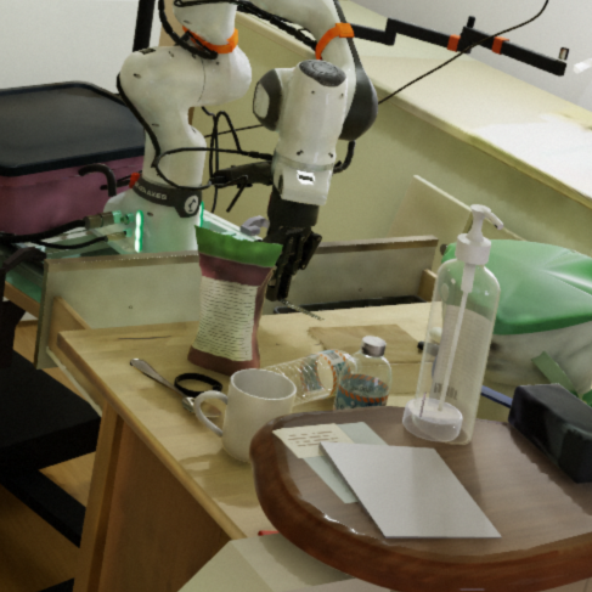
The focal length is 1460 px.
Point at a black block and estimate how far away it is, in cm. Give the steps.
Position in the image: (556, 423)
Edges: (537, 448), (579, 399)
Apparent size = √((579 − 537)² + (448 − 399)²) = 65 px
Real size ≈ 7.4 cm
Depth = focal length × real size / apparent size = 1460 × 7.4 / 65 = 166.2 cm
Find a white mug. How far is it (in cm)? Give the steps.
Position in the image: (268, 392)
Edges: (218, 436), (270, 370)
Apparent size = √((270 − 218)² + (436 − 370)²) = 84 px
Real size ≈ 10.4 cm
Depth = focal length × real size / apparent size = 1460 × 10.4 / 84 = 180.8 cm
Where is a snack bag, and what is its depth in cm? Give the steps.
Position in the image: (242, 298)
Edges: (213, 370), (238, 239)
Apparent size = √((238 − 213)² + (370 − 239)²) = 133 px
Real size ≈ 19.1 cm
Depth = focal length × real size / apparent size = 1460 × 19.1 / 133 = 209.7 cm
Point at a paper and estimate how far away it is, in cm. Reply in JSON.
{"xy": [401, 481], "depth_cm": 149.3}
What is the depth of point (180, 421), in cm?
188.4
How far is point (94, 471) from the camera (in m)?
2.169
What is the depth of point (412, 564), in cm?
137.6
